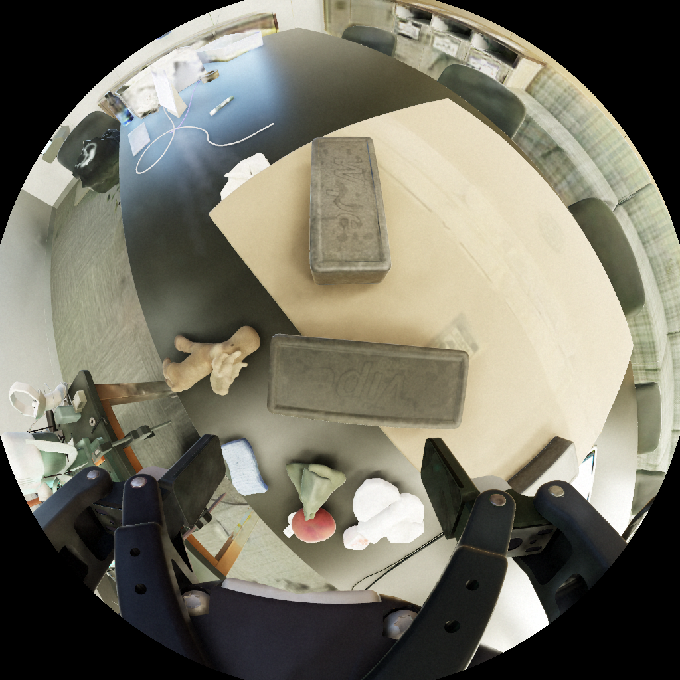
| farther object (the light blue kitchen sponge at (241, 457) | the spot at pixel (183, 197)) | the spot at pixel (183, 197) |
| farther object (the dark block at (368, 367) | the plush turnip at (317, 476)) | the plush turnip |
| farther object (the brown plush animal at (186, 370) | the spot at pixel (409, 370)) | the brown plush animal at (186, 370) |
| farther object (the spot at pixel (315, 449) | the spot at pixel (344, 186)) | the spot at pixel (315, 449) |
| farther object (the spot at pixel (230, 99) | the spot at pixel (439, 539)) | the spot at pixel (230, 99) |
